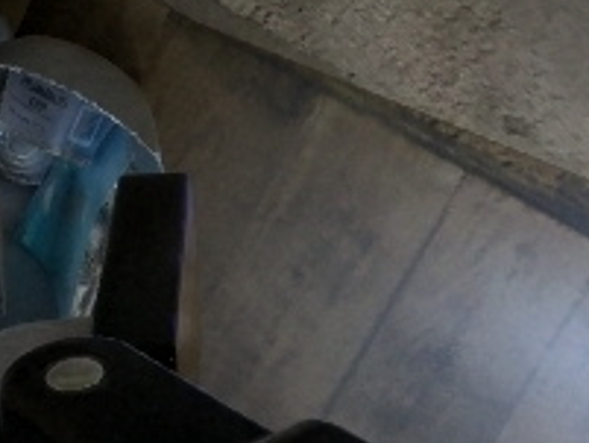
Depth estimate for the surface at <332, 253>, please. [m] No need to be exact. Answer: 1.4
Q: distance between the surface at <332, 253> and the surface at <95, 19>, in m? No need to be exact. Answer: 0.3
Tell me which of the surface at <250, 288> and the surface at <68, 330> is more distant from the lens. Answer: surface at <250, 288>
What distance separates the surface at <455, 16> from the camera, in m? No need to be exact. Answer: 1.3
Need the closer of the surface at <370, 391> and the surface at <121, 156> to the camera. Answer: surface at <121, 156>
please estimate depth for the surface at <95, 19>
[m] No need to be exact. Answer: 1.4
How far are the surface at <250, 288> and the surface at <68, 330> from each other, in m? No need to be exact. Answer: 1.3
